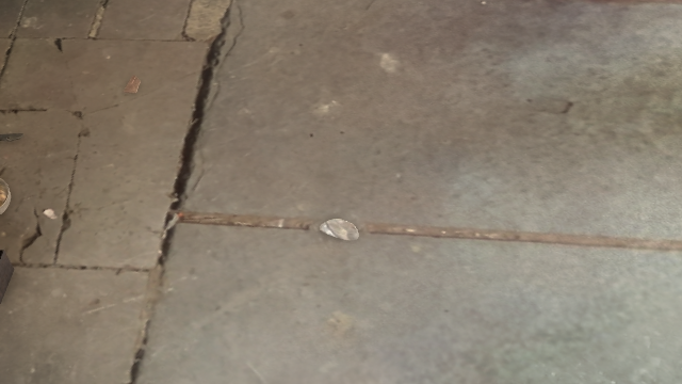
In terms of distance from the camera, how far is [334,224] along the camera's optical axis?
200.3 cm

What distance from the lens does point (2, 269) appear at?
1.933 m

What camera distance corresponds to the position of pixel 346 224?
2004 millimetres

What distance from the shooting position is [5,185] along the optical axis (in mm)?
2086

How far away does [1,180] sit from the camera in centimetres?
209.1

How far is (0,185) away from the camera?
2.096 m

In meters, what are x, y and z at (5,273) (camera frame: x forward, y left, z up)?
(1.947, 0.607, -0.148)

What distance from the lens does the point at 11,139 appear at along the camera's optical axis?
2.176 metres

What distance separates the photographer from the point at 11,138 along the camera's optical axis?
7.144ft

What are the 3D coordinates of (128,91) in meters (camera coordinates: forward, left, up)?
(2.249, 0.445, 0.211)

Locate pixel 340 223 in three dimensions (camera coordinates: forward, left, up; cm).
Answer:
(200.4, 0.1, -5.9)

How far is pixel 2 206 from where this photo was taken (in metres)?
2.055

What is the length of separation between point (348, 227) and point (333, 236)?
3.4 cm
